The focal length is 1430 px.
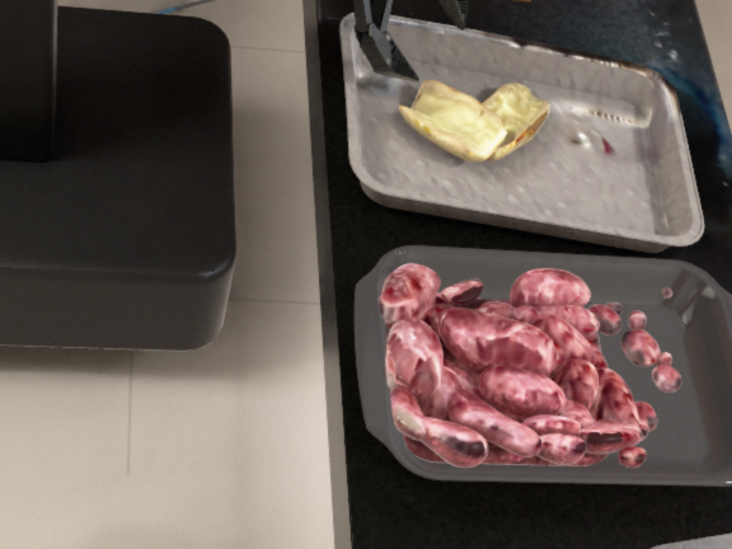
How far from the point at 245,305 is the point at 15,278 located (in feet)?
1.723

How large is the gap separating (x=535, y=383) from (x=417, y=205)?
0.267 m

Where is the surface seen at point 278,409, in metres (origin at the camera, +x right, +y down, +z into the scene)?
(-0.154, 0.239, 2.534)

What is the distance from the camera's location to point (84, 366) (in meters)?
2.509

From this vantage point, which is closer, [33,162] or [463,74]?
[463,74]

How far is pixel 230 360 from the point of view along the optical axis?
257.2 centimetres

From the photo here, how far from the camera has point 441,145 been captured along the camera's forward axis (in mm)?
1616

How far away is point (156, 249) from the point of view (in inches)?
90.03

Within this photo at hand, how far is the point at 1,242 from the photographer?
224.1 cm

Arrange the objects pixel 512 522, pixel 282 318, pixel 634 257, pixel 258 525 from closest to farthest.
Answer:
pixel 512 522 < pixel 634 257 < pixel 258 525 < pixel 282 318

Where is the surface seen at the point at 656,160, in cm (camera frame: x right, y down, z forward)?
(34.4, -13.5, 169.3)

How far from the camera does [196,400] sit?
251.3cm

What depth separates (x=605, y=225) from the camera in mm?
1627

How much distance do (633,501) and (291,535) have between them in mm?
1066

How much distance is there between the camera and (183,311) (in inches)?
92.35

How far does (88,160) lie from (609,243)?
3.478 ft

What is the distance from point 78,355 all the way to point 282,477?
1.379 ft

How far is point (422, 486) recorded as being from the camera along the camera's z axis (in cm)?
140.0

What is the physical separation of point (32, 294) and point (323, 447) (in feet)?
1.900

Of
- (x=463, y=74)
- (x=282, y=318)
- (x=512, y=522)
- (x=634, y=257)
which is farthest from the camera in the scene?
(x=282, y=318)

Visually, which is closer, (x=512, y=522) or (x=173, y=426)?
(x=512, y=522)

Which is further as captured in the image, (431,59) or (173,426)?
(173,426)

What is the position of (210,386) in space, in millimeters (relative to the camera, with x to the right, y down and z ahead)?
(-275, 199, 2534)
